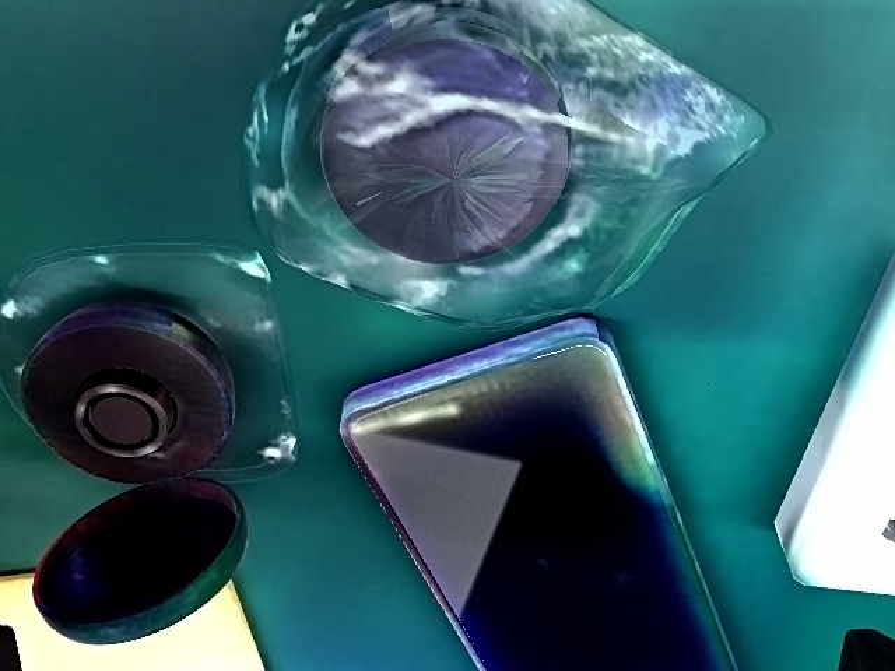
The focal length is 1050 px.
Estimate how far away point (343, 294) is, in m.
0.275
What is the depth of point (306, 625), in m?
0.348
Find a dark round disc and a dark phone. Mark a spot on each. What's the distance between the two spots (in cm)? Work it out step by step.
Dark round disc: pixel (189, 537), depth ~ 27.9 cm
Dark phone: pixel (562, 547), depth ~ 31.0 cm
Difference across the image ~ 10.3 cm
Depth difference = 31.0 - 27.9 = 3.1 cm
Total distance = sqrt(difference across the image**2 + depth difference**2) = sqrt(10.3**2 + 3.1**2) = 10.8 cm
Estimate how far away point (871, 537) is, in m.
0.293
